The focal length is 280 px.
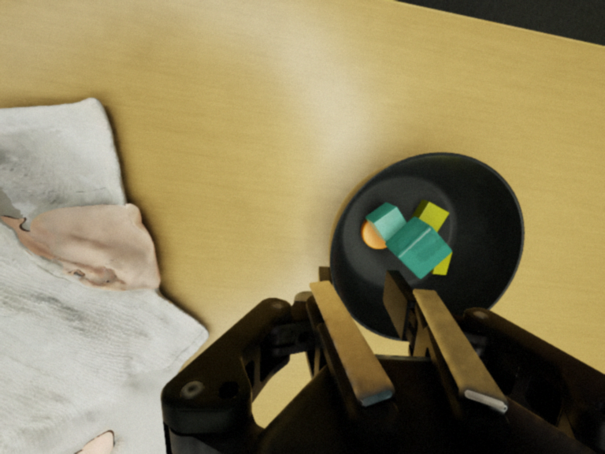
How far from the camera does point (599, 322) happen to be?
35.7 cm

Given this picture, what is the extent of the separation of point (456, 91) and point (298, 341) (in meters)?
0.282

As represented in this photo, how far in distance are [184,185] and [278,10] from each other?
0.179 m

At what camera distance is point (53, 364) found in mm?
271

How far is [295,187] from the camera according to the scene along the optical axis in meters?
0.283

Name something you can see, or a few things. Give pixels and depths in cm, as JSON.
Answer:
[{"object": "teal block", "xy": [417, 236], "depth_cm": 23.4}, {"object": "cloth", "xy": [99, 242], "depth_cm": 25.1}]

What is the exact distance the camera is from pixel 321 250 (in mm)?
302

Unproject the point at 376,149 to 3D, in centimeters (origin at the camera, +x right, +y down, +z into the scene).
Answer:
(7.4, -7.8, 27.9)

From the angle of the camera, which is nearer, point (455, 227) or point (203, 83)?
point (203, 83)

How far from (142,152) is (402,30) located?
26.7cm

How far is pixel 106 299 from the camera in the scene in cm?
26.2

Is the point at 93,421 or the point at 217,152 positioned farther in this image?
the point at 93,421

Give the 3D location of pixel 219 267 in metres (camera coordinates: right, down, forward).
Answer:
(-0.089, 0.044, 0.298)

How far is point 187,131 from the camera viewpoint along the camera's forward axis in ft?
0.858

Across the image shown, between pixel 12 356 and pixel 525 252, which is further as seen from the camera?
pixel 525 252

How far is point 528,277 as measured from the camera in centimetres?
33.1

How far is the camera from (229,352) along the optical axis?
0.290 ft

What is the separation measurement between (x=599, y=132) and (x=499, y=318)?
12.82 inches
